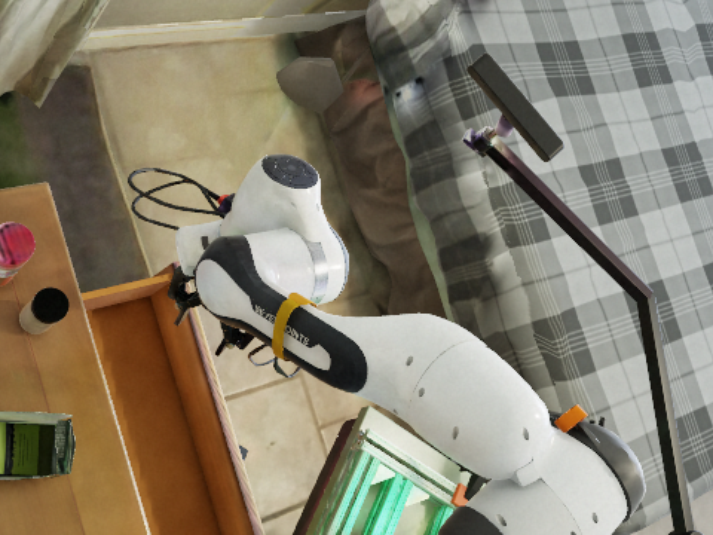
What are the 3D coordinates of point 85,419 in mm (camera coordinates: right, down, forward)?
(-364, 204, 1237)

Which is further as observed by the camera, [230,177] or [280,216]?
[230,177]

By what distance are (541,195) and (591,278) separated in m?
0.76

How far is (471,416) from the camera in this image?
2.779ft

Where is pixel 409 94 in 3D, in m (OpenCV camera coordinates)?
(0.123, -0.405, 2.177)

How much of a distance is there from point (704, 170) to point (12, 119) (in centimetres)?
175.5

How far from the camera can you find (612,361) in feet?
6.90

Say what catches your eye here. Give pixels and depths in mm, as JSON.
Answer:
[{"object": "tea packaging", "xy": [28, 452], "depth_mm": 1177}, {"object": "spice jar", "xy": [25, 321], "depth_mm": 1198}]

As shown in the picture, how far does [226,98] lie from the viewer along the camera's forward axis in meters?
2.52

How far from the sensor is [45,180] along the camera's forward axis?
7.204 feet

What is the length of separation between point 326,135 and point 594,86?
76.8 centimetres

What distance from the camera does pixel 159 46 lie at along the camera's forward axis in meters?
2.45

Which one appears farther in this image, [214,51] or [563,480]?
[214,51]

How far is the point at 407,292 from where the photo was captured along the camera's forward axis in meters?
2.50

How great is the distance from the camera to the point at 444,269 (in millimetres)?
2217

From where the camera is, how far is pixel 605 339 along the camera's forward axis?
211.2 cm

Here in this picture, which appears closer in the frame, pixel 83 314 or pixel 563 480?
pixel 563 480

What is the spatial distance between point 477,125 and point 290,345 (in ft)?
4.11
